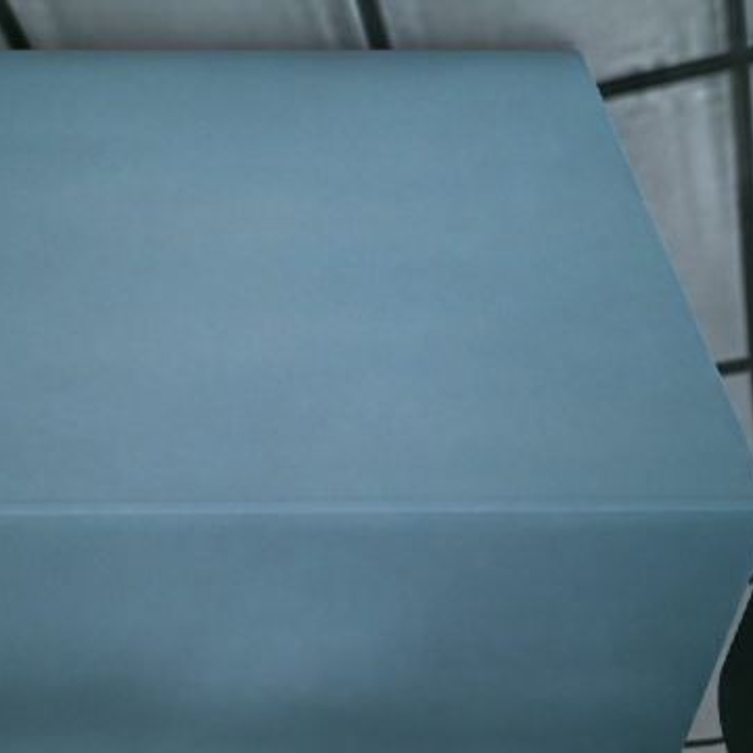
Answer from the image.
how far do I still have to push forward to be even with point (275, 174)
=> approx. 2.3cm
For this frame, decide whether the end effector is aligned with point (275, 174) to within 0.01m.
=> nope
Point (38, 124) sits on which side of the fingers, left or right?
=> left
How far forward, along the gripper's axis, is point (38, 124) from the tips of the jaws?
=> approx. 3.2cm
